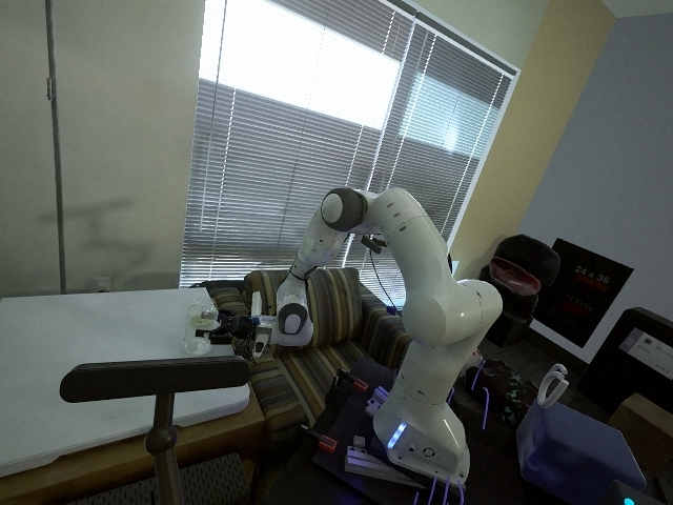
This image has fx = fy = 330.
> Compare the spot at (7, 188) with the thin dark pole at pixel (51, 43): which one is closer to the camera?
The thin dark pole at pixel (51, 43).
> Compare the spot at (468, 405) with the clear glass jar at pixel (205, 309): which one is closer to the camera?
The clear glass jar at pixel (205, 309).
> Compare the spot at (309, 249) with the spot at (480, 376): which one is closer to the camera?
The spot at (309, 249).
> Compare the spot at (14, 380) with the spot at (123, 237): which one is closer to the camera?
The spot at (14, 380).
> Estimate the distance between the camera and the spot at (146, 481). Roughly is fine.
70cm.
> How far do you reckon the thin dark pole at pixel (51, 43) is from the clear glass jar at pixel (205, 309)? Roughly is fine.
83cm.
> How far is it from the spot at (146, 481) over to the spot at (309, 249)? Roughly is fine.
62cm.
